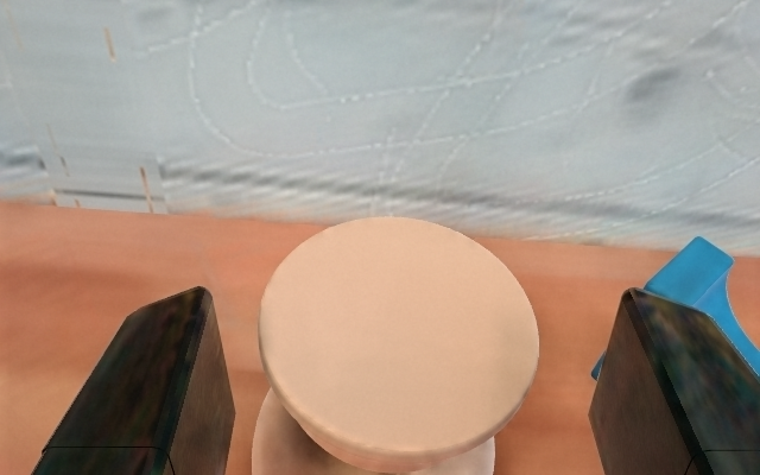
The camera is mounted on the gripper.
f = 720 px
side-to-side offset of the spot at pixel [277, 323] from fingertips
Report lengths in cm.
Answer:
left 2.0 cm
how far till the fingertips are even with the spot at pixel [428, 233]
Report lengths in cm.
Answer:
roughly 2.6 cm
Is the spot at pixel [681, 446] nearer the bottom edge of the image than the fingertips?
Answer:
yes
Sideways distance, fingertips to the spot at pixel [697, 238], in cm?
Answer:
right 5.9 cm
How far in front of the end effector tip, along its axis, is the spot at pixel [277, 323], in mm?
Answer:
roughly 7 mm
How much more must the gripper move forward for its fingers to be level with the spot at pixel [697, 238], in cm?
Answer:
roughly 4.9 cm
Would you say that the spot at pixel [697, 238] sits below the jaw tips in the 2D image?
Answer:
no
